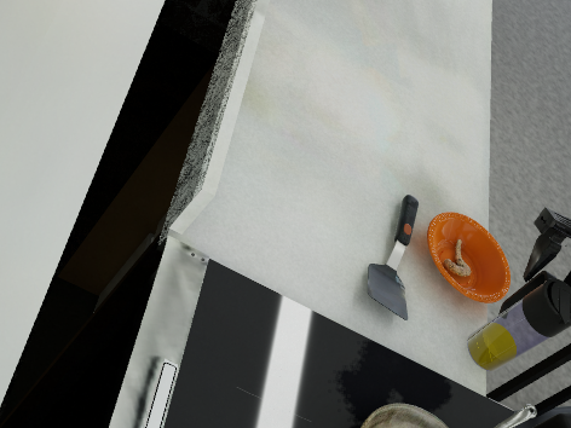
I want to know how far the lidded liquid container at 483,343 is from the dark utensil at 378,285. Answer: 0.19 m
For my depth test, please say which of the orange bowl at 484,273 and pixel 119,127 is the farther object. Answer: Pixel 119,127
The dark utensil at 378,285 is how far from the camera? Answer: 1.47 m
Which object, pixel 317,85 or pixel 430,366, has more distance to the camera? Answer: Pixel 317,85
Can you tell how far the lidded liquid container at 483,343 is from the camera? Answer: 1.50 m
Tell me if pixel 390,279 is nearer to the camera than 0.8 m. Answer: Nope
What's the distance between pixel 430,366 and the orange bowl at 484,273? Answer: 0.24 m
